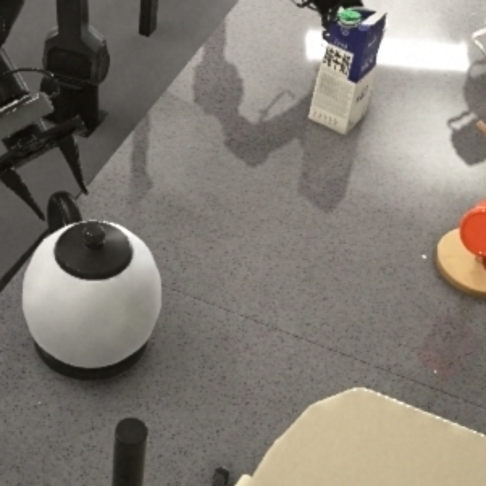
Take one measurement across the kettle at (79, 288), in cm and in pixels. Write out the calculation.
Physical span ≈ 16.7 cm
Endpoints: (25, 271), (157, 314)
Span in the image = √((157 - 25)² + (314 - 271)²) = 139 px
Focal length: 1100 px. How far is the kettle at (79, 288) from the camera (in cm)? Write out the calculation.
Distance from the camera = focal length · physical span / span in the image = 1100 · 16.7 / 139 = 132.2 cm
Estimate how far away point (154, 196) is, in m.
1.633
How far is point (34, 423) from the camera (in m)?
1.308
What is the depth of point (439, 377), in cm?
143.7
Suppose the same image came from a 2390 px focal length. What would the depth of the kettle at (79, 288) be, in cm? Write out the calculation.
Distance from the camera = focal length · physical span / span in the image = 2390 · 16.7 / 139 = 287.1 cm
